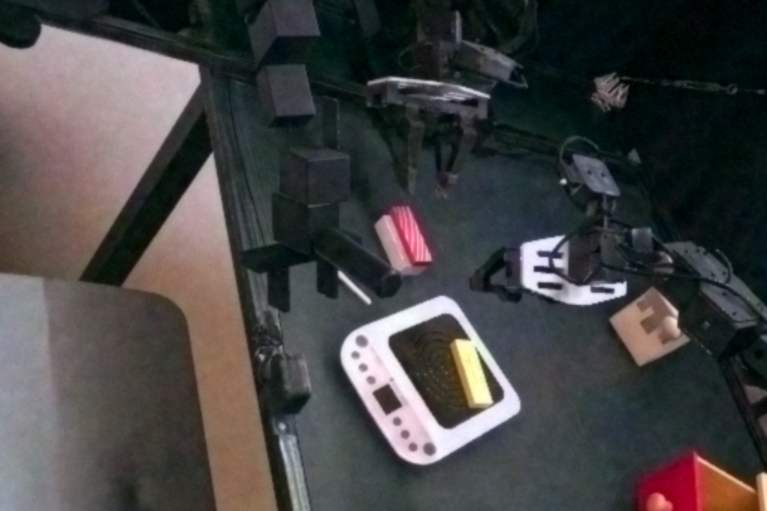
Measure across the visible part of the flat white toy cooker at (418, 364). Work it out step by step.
Actual span ≈ 15.3 cm
Edges: (389, 315), (466, 443)
Span in pixels = √((466 − 389)² + (443 − 315)²) = 149 px
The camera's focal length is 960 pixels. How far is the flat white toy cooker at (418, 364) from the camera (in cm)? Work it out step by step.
Depth = focal length × actual span ÷ span in pixels = 960 × 15.3 ÷ 149 = 98.6 cm
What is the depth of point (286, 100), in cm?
70.6
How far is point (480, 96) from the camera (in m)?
1.07
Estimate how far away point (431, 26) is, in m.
1.02
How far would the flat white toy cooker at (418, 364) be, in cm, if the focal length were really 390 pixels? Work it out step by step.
Depth = focal length × actual span ÷ span in pixels = 390 × 15.3 ÷ 149 = 40.0 cm
